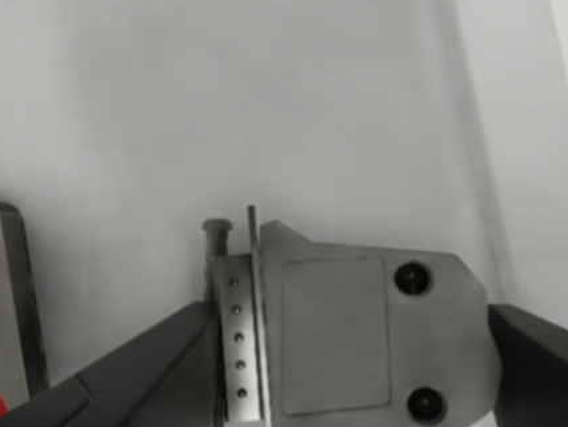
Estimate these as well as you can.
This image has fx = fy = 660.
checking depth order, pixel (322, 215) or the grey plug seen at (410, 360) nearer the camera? The grey plug seen at (410, 360) sits closer.
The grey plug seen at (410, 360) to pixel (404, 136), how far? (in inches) That's roughly 2 in.
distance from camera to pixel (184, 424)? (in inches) Maybe 3 in.
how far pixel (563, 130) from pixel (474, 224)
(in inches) ~1 in
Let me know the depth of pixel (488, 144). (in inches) Roughly 5 in from the viewpoint.
